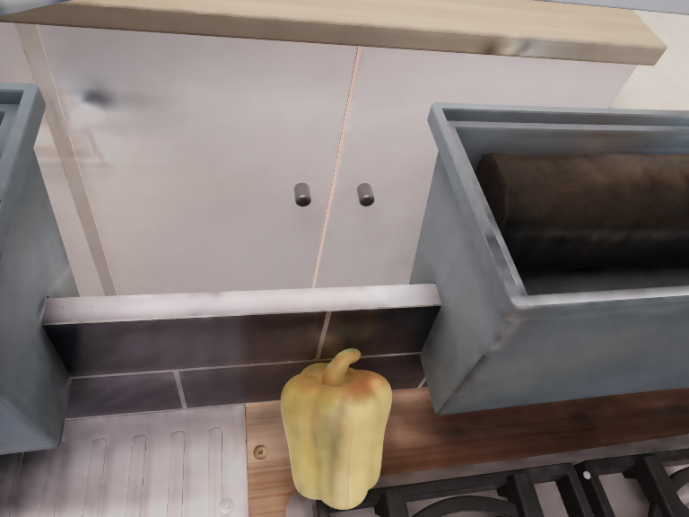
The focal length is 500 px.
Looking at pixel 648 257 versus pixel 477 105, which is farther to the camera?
pixel 648 257

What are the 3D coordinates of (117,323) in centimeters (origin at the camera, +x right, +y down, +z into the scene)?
(-8.6, 2.5, 18.9)

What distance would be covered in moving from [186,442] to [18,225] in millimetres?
143

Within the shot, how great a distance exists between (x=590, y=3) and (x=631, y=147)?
13.2cm

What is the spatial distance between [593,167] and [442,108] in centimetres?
6.8

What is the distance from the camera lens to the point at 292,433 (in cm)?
21.8

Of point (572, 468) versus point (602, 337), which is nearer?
point (602, 337)

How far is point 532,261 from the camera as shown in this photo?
21.2 cm

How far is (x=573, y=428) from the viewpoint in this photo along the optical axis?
11.60 inches

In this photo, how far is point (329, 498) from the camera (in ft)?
0.705

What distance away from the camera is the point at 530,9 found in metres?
0.483

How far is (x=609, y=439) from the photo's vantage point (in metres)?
0.294

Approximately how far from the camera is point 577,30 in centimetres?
47.2

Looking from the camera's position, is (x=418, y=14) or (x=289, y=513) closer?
(x=289, y=513)

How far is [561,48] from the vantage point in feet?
1.527

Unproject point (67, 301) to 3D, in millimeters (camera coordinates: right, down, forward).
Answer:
(-104, 16, 188)

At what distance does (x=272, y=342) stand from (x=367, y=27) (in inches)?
12.19

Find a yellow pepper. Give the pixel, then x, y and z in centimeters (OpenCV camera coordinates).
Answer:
(332,425), at (-0.5, 6.9, 20.4)
